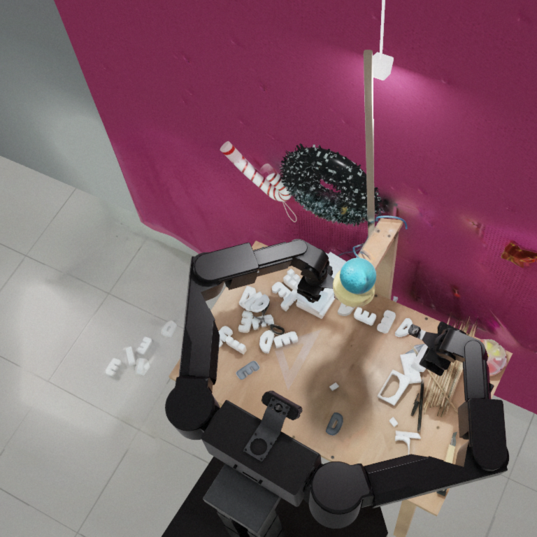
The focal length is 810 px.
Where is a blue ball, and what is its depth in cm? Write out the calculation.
Location: (361, 282)
Edges: (339, 276), (376, 276)
Size in pixels = 376 − 339 = 37 px
Real size ≈ 8.8 cm
Depth = focal length × real size / size in pixels = 810 × 8.8 / 37 = 192.6 cm
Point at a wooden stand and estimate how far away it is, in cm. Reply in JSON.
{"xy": [385, 232], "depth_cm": 212.8}
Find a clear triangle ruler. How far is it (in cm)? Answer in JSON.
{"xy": [307, 344], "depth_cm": 237.9}
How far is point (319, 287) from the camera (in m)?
2.263
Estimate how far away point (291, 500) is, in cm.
186.7
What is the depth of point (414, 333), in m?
2.114
